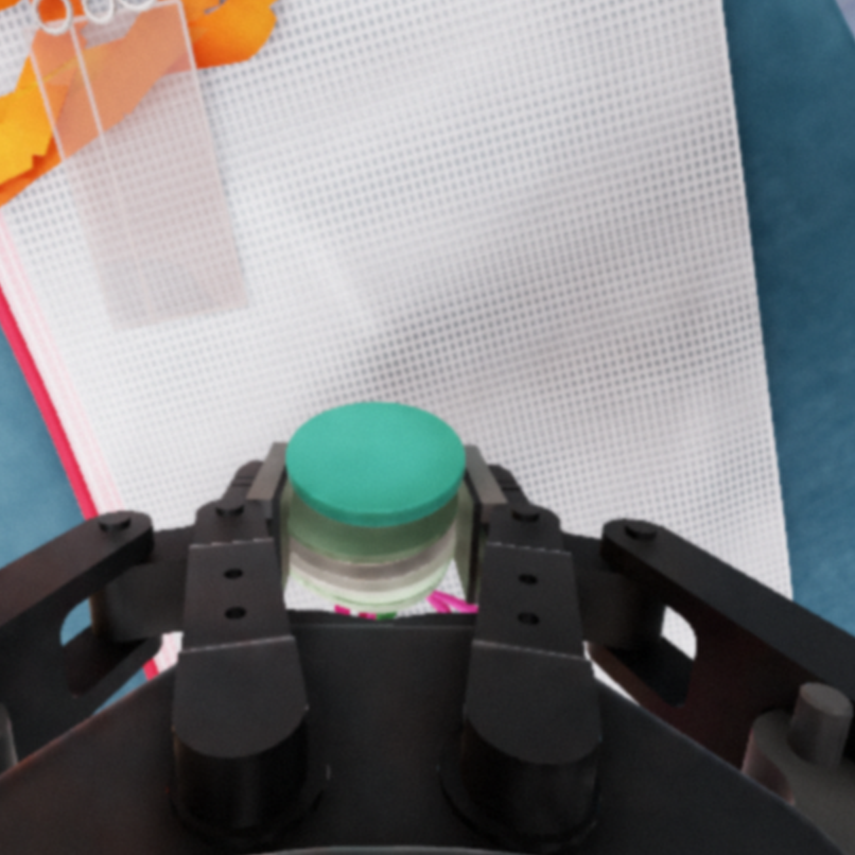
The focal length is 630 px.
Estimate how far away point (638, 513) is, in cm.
22.8
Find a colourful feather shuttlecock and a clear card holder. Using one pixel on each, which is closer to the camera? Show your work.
Colourful feather shuttlecock: at (384, 534), depth ≈ 12.8 cm
Clear card holder: at (93, 104), depth ≈ 18.7 cm
Compare the depths: 12.8 < 18.7
Closer: colourful feather shuttlecock
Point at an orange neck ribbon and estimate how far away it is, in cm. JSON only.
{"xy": [6, 146], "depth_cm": 19.2}
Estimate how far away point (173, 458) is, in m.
0.224
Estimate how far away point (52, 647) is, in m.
0.089
